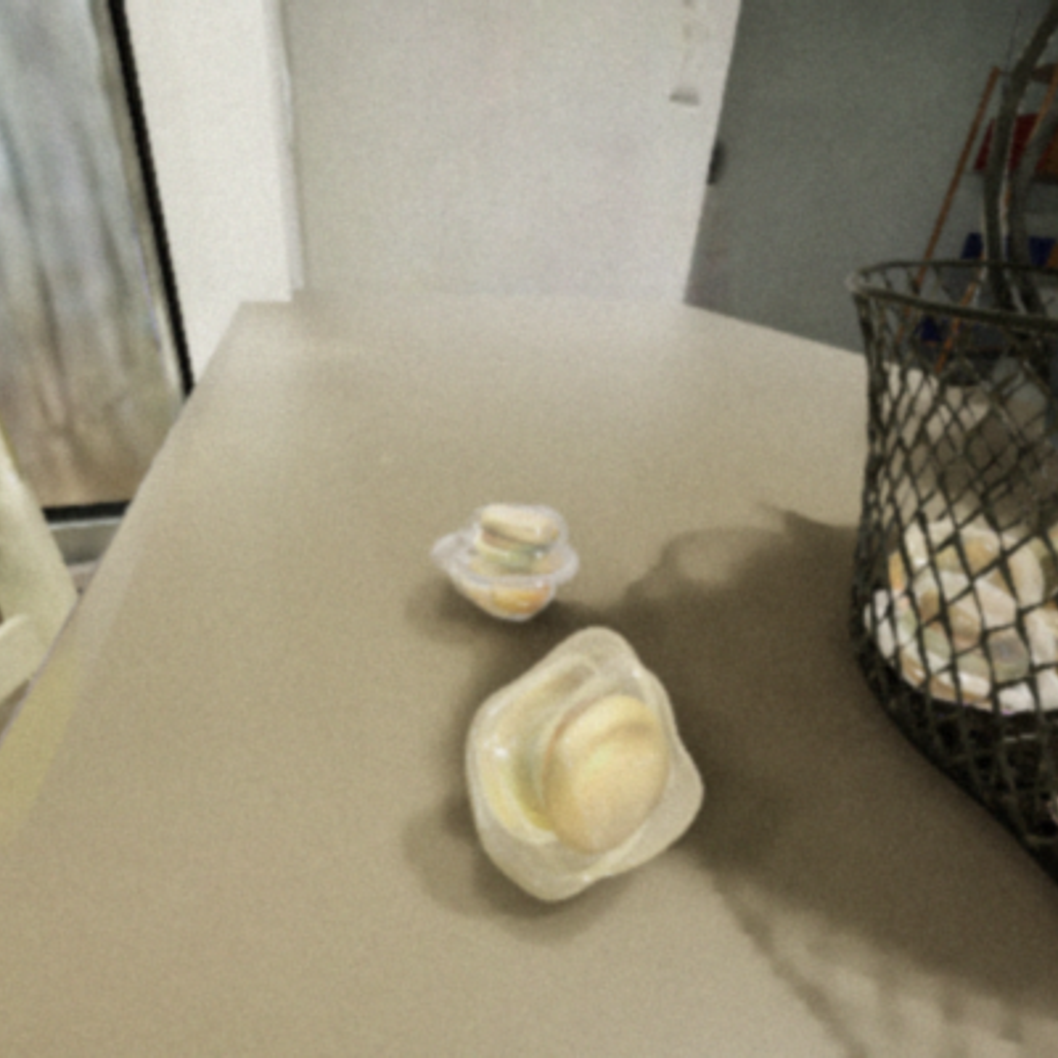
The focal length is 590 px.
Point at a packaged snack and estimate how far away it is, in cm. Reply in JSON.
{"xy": [588, 773], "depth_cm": 9.6}
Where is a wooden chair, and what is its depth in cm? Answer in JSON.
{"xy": [35, 577], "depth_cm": 43.9}
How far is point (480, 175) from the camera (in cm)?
132.1
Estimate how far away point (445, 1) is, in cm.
116.2
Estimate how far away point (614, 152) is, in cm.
137.6
